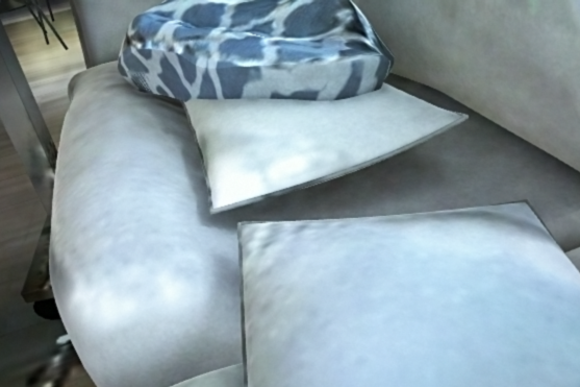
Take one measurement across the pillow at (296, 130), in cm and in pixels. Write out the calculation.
Actual span ≈ 31.4 cm
Opposite edges: (200, 156), (418, 99)
Span in the image = √((418 - 200)² + (156 - 99)²) = 225 px
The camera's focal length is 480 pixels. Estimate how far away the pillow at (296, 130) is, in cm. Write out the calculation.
Distance = focal length · actual span / span in the image = 480 · 31.4 / 225 = 67.0 cm
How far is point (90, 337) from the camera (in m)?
0.530
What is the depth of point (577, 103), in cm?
55.5
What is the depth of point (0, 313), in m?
1.137
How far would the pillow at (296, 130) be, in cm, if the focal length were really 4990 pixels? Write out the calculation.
Distance = focal length · actual span / span in the image = 4990 · 31.4 / 225 = 696.4 cm
